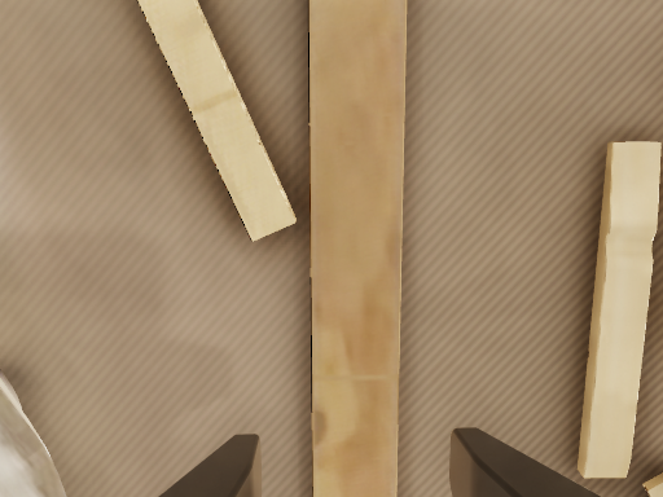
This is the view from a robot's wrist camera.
How big is the short wooden stick at [619, 227] along its longest side? [centimeters] Roughly is fine. Answer in a sentence.
Tip to tip, the short wooden stick at [619, 227] measures about 7 centimetres.
Camera distance of the wooden slat? [centimeters] Roughly is fine. Answer in a sentence.
The wooden slat sits 14 centimetres from the camera.
